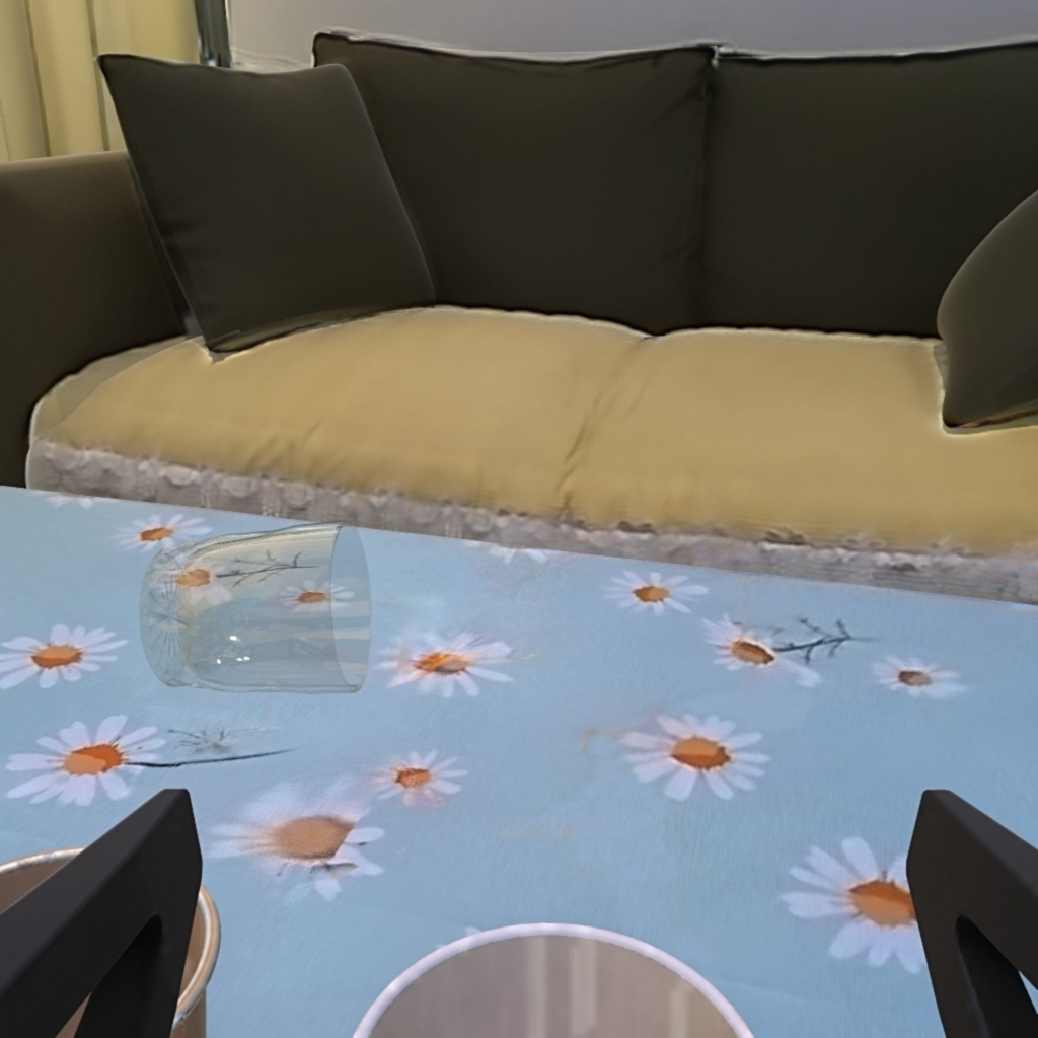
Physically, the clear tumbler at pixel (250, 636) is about 11 centimeters in length.
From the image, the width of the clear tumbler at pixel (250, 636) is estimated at 7 centimeters.
